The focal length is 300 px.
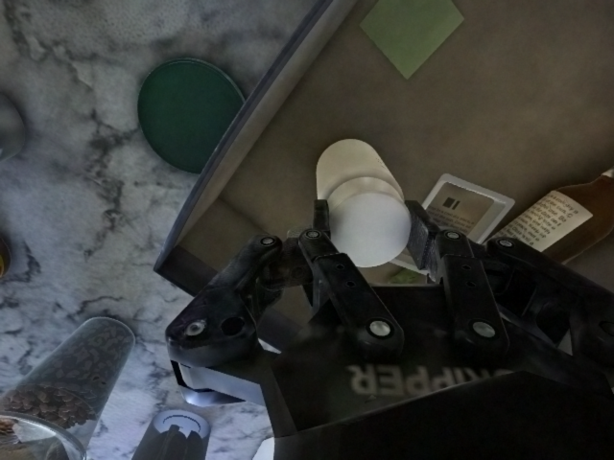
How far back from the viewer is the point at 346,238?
0.519 feet

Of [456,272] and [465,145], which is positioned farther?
[465,145]

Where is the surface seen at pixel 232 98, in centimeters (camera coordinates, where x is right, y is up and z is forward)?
(-5.7, 10.1, 23.1)

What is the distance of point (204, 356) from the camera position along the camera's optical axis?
77 millimetres

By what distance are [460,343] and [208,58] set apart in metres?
0.243

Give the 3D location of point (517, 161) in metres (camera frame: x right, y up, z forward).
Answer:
(0.179, 0.058, 0.256)

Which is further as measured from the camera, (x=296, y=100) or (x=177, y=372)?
(x=296, y=100)

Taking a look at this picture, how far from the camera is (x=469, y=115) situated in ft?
0.785

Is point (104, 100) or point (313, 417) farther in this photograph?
point (104, 100)

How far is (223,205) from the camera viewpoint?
271mm

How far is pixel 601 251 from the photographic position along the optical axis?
0.811ft

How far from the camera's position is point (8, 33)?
0.714ft

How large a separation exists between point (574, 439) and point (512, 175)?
28.0cm

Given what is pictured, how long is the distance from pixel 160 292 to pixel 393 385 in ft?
1.050

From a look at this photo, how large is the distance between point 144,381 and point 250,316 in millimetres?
418

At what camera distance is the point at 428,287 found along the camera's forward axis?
0.329 feet

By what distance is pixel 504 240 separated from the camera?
12.1 centimetres

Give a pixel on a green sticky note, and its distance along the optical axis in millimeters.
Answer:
(430,25), 210 millimeters
